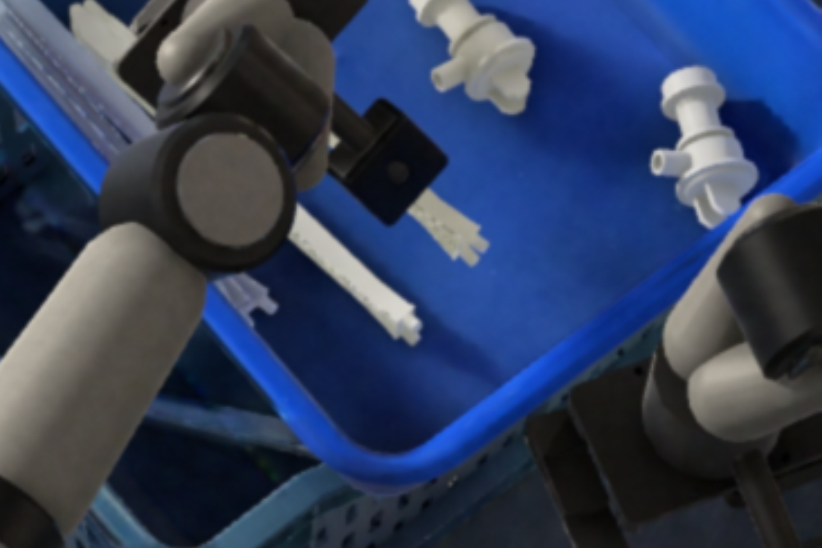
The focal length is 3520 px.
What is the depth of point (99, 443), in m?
1.344
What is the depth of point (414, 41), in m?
1.726
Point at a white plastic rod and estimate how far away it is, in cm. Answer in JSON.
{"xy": [308, 227], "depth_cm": 167.1}
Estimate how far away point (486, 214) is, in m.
1.692
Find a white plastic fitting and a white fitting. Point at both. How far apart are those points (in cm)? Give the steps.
White plastic fitting: at (708, 156), depth ≈ 166.6 cm
White fitting: at (443, 5), depth ≈ 170.6 cm
Difference in the image plane ≈ 14.5 cm
Depth difference = 170.6 − 166.6 = 4.0 cm
Total distance = √(difference in the image plane² + depth difference²) = √(14.5² + 4.0²) = 15.0 cm
